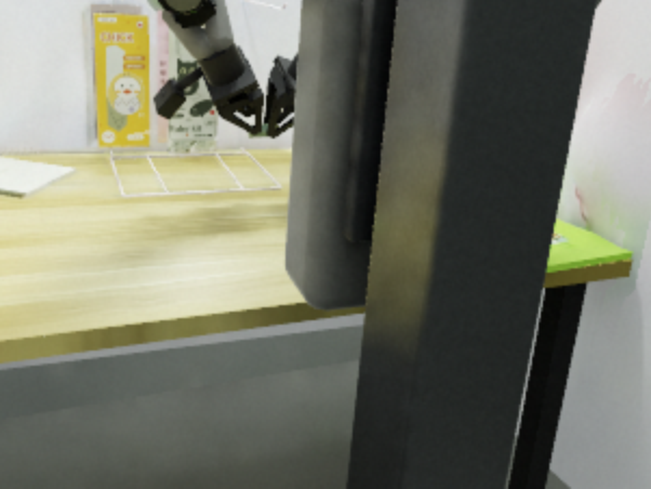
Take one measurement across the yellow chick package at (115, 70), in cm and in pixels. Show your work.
Physical span ≈ 8.2 cm
Opposite edges: (95, 70), (151, 70)
Apparent span = 151 − 95 = 56 px
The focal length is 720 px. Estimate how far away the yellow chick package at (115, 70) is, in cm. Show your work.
Depth = focal length × physical span ÷ apparent span = 720 × 8.2 ÷ 56 = 105.4 cm
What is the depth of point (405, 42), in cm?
51.1
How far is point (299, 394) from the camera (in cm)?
188.4
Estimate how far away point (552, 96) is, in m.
0.48
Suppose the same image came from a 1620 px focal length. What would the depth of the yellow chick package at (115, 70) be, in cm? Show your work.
Depth = focal length × physical span ÷ apparent span = 1620 × 8.2 ÷ 56 = 237.2 cm
